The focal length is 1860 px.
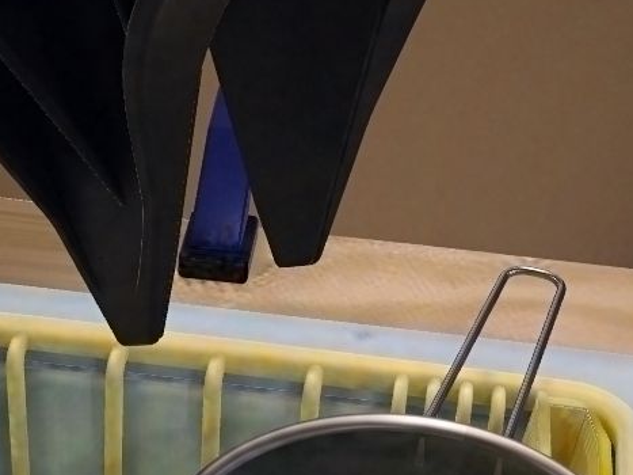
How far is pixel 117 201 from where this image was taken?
34.1 centimetres

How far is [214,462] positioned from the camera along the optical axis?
15.48 inches

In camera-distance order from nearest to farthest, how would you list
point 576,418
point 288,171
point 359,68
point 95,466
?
1. point 359,68
2. point 288,171
3. point 576,418
4. point 95,466

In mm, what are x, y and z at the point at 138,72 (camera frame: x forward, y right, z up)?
(299, -28, 26)

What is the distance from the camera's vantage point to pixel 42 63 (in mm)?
329

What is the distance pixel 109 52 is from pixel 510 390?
18.6cm

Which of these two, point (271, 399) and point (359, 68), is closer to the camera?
point (359, 68)

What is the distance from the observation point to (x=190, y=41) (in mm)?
302

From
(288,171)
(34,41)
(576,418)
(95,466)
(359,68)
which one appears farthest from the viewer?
(95,466)

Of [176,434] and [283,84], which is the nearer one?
[283,84]

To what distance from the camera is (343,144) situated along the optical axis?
0.36 metres

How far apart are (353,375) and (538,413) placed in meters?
0.05

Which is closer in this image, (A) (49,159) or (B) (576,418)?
(A) (49,159)

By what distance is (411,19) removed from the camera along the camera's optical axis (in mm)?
351

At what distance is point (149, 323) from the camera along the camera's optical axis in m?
0.35

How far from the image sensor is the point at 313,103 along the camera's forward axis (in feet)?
1.19

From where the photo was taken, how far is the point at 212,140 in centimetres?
68.1

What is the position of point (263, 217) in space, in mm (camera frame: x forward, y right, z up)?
(387, -11, 4)

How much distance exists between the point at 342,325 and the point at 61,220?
0.519 feet

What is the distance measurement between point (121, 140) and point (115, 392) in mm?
154

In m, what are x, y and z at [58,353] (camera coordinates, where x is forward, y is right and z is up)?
(0.485, -0.067, -0.030)

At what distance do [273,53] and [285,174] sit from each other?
2.5 cm
